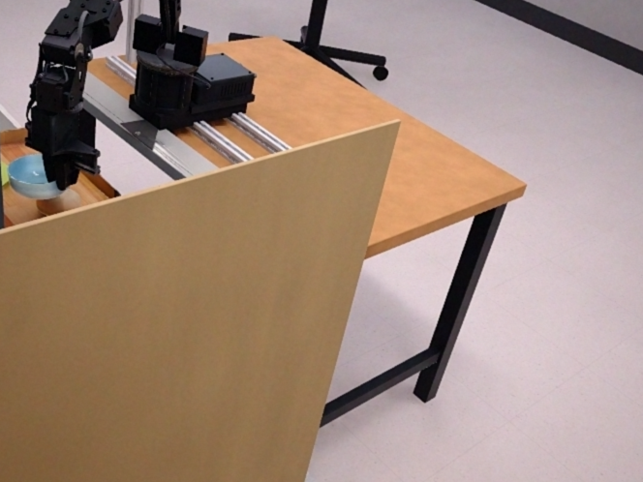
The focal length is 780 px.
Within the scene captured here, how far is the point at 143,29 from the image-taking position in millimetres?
1174

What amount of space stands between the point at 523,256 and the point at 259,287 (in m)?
1.358

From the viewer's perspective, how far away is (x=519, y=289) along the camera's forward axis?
2.024 meters

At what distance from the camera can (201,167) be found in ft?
3.766

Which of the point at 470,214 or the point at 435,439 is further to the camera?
the point at 435,439

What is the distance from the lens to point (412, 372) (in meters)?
1.501

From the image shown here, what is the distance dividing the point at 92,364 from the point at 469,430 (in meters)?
0.964

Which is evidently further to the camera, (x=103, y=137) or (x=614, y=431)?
(x=103, y=137)

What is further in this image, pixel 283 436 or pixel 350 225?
pixel 283 436

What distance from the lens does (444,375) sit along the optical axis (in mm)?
1700

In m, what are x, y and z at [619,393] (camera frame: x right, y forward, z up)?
(0.661, 1.759, -0.338)

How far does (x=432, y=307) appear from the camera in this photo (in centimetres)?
189.2

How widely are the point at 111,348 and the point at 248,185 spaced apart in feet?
0.736

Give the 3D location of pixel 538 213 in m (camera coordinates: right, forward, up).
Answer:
(0.658, 2.385, 0.084)

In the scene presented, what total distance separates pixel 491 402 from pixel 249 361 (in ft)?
2.600

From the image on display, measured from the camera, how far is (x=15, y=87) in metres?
2.427

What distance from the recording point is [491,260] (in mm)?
2114
